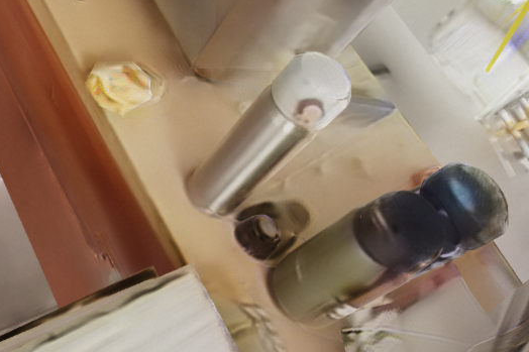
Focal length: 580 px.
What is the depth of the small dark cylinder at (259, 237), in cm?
64.0
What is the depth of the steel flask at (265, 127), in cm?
56.2
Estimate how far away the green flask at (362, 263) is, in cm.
52.8
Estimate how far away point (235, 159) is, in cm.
58.7
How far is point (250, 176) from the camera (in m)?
0.592
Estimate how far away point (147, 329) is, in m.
0.489
